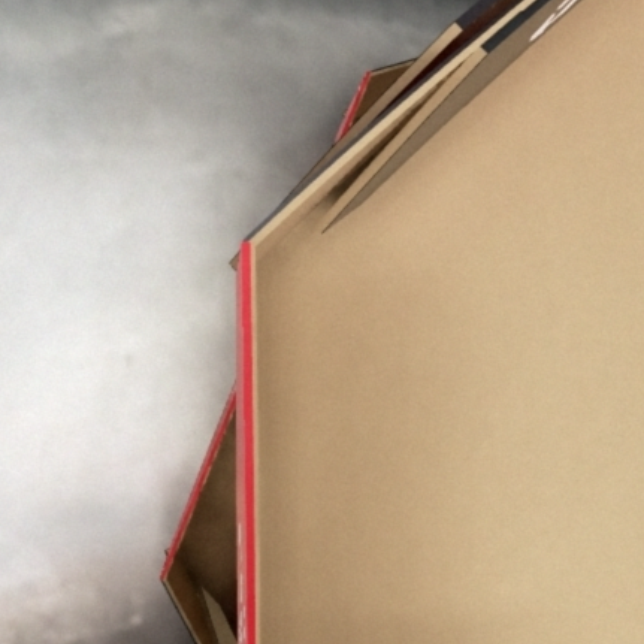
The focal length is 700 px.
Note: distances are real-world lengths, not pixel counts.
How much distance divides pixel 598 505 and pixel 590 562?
12 millimetres

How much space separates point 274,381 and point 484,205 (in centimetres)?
4.9

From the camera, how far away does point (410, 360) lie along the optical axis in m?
0.121

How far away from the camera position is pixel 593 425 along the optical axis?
0.129 meters

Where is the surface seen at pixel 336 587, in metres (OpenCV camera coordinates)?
(0.003, 0.046, 0.117)

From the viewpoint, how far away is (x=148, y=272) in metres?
0.208

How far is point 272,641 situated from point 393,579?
24 mm

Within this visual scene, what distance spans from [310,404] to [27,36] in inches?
6.57

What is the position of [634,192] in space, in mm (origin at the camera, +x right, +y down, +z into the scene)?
(63, -28, 132)

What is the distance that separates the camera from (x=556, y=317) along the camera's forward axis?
12.7 centimetres

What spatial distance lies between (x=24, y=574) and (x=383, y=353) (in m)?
0.145

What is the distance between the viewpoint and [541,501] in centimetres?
12.6

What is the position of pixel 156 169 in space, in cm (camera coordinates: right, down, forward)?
(-5.0, -4.8, 21.0)

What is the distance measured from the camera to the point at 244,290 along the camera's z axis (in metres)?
0.077

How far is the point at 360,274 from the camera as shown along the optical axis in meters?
0.119

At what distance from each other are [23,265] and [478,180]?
0.140 m

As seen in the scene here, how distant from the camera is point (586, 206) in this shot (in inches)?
5.09

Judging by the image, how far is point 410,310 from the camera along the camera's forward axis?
12.1cm
